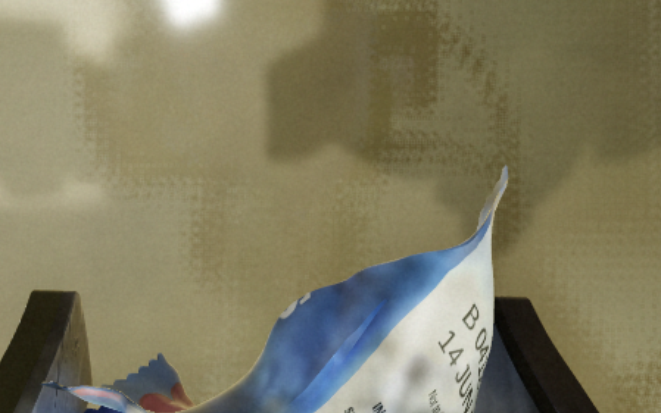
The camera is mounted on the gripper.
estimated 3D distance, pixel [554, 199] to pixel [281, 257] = 0.062 m
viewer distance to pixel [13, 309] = 0.159 m
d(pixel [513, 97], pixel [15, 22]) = 0.102 m
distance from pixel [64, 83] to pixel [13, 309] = 0.060 m
